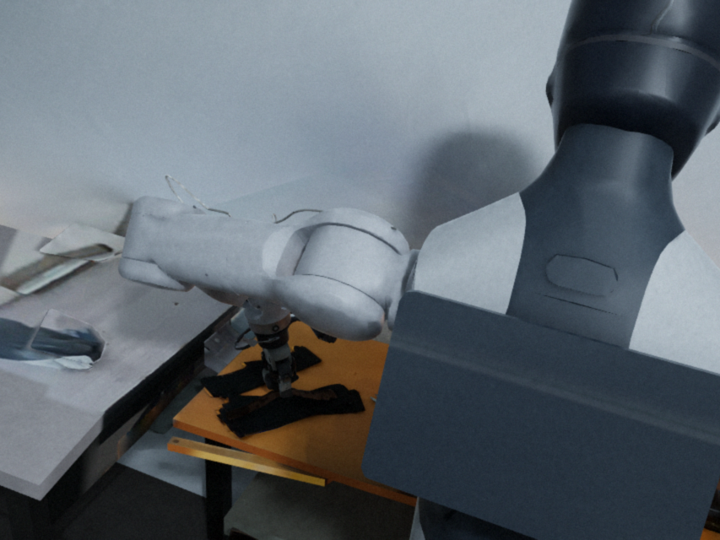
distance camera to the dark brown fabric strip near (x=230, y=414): 1402 mm
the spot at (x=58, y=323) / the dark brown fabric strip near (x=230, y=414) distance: 482 mm
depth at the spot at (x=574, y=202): 673 mm
